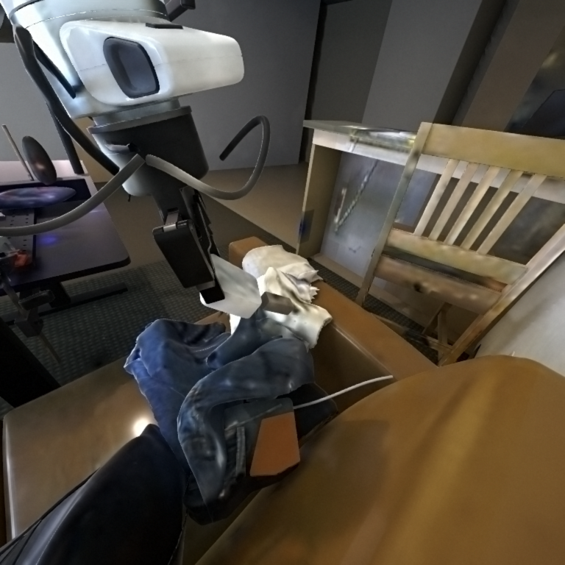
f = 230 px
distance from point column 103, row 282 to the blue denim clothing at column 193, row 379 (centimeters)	148.8
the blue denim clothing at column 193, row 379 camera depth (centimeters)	42.7
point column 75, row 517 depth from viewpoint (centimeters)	15.7
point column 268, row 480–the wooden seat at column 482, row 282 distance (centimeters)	91.6
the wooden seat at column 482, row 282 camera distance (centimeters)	80.1
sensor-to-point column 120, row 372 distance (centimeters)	59.0
